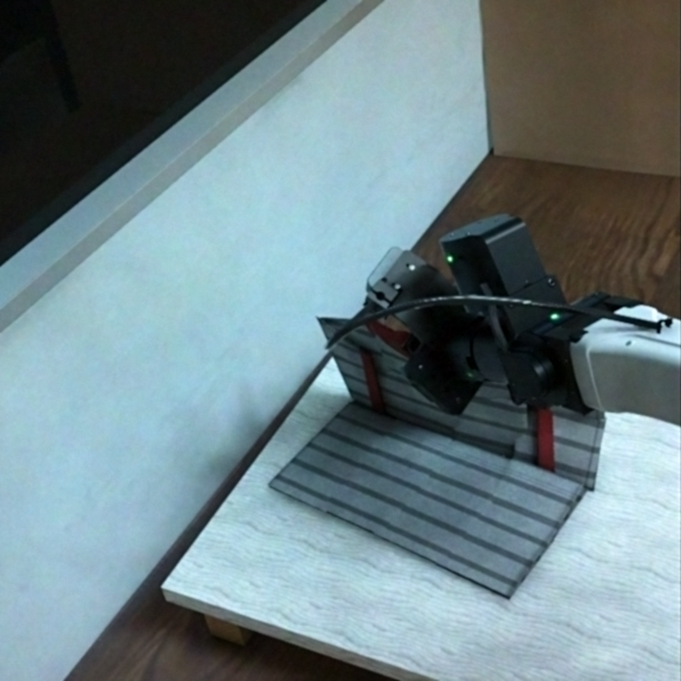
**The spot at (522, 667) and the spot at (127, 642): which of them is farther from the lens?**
The spot at (127, 642)

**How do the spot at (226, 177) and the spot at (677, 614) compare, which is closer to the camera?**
The spot at (677, 614)

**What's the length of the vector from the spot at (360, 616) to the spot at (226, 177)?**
0.470 m

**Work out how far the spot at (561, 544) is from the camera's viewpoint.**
0.966 m

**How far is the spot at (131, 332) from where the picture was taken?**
1.028 m

